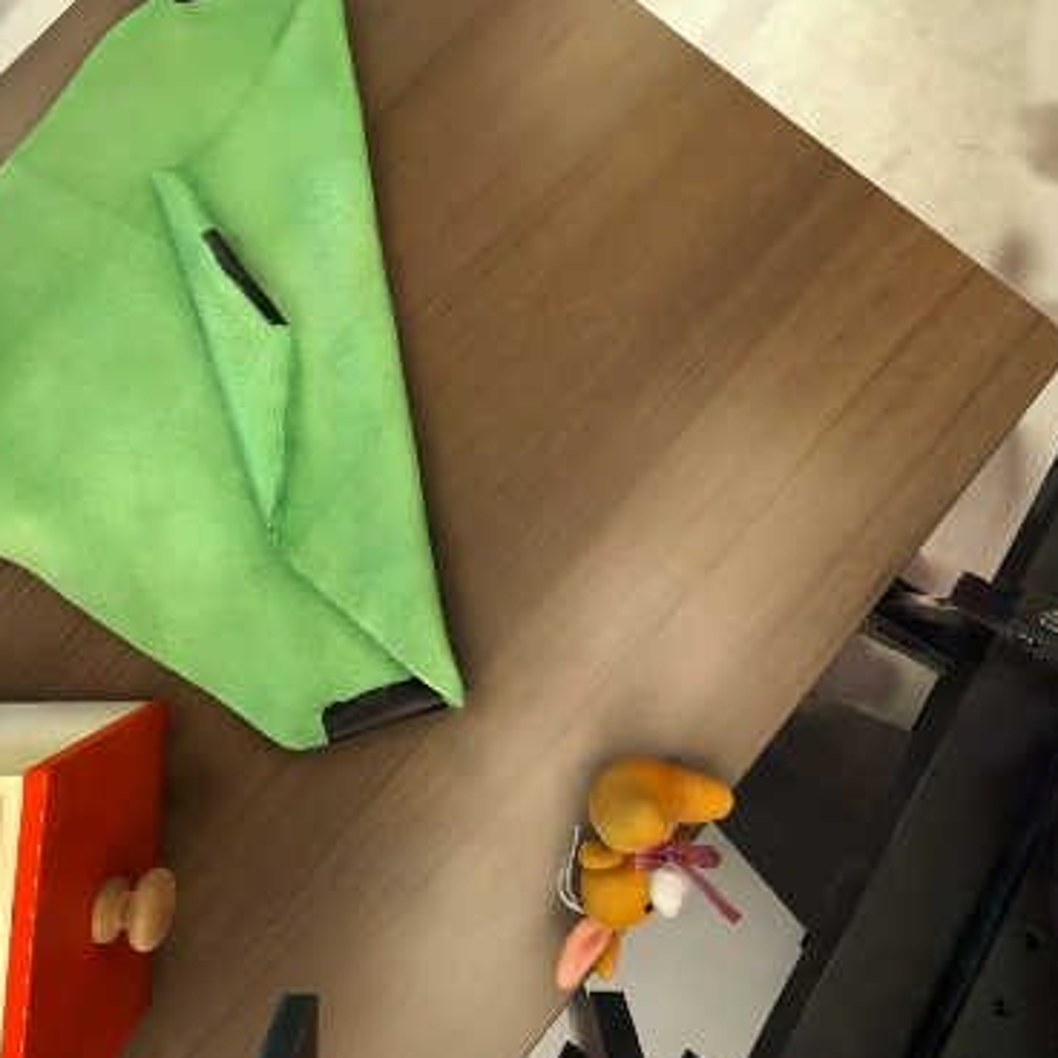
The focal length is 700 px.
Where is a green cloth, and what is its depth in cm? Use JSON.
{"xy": [76, 398], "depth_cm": 30.0}
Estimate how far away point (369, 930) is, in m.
0.28
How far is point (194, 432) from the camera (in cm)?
29.8
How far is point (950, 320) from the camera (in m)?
0.31
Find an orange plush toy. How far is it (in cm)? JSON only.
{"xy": [648, 858], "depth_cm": 24.6}
